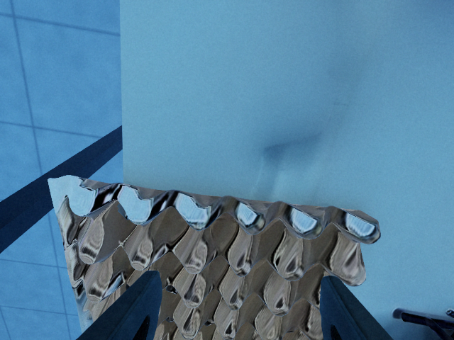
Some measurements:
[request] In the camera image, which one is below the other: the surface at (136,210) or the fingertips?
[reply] The fingertips.
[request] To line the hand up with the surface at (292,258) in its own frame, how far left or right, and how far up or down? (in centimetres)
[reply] Right 5.3 cm / down 11.0 cm.
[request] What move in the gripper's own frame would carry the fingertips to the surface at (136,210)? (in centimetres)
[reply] Left 8.7 cm / down 4.7 cm / forward 9.8 cm.
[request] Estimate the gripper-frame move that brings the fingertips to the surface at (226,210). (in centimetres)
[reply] Left 1.2 cm / down 6.3 cm / forward 12.3 cm.
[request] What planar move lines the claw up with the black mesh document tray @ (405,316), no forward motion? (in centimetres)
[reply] Right 21.6 cm / down 23.5 cm.
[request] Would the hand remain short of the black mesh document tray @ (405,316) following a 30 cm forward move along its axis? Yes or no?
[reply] No.
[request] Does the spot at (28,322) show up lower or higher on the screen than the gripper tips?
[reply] Lower.
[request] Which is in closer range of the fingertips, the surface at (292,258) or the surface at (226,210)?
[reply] The surface at (226,210).
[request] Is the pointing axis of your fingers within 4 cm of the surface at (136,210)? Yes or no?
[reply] No.
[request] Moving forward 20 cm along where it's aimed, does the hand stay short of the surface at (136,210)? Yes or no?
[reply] No.
